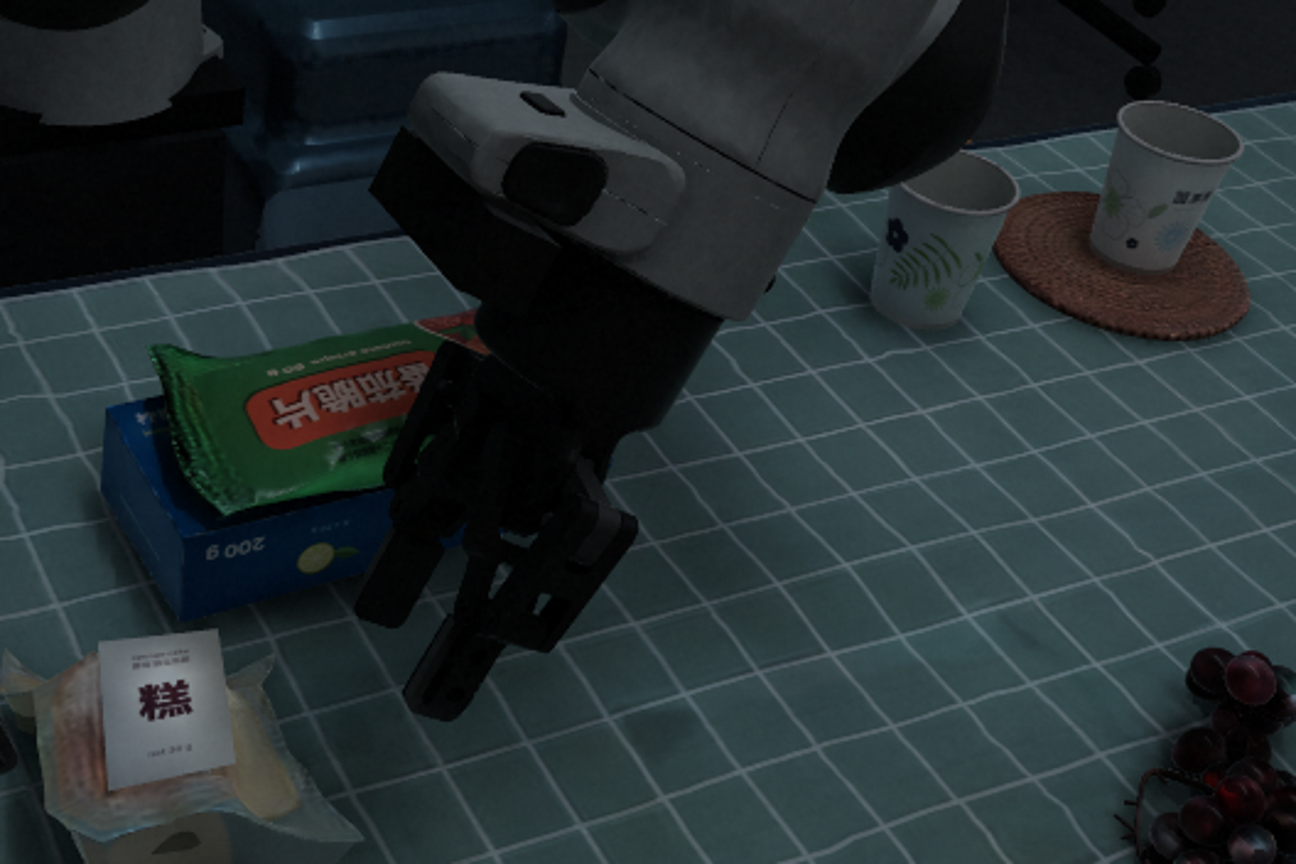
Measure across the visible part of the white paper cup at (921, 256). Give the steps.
Actual size ≈ 10.1 cm
Endpoints: (890, 318), (974, 154)
Apparent size = √((974 - 890)² + (318 - 154)²) = 184 px
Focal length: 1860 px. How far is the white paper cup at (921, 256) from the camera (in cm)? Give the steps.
Depth = focal length × actual size / apparent size = 1860 × 10.1 / 184 = 102.1 cm
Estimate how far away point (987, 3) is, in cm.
67.7
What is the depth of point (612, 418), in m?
0.613
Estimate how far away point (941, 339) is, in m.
1.027
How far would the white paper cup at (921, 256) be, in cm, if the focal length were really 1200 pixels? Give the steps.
Depth = focal length × actual size / apparent size = 1200 × 10.1 / 184 = 65.9 cm
